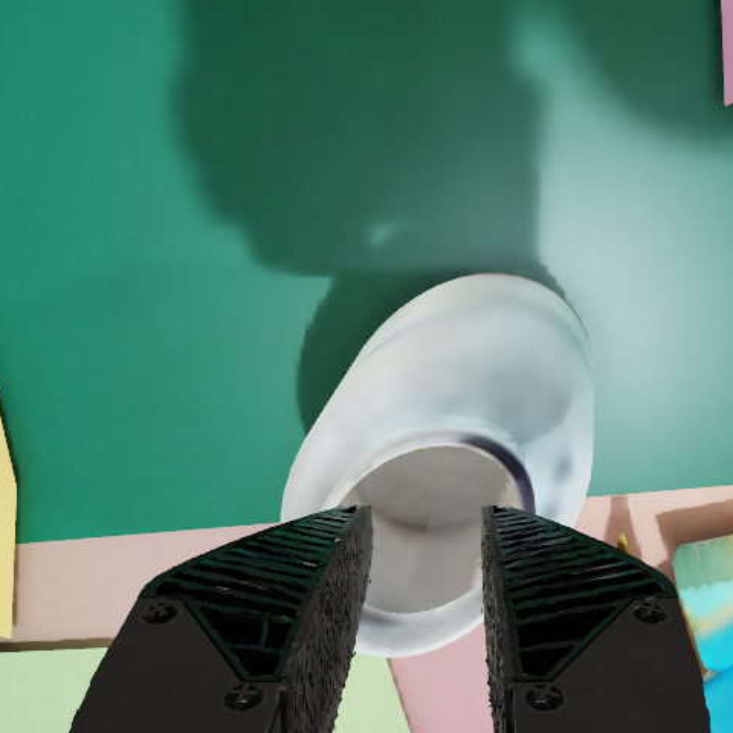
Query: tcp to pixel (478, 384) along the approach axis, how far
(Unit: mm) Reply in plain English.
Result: 35 millimetres.
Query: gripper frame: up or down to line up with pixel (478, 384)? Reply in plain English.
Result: It's up in the gripper's frame.
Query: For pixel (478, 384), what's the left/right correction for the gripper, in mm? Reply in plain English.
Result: From here, 10 millimetres right.
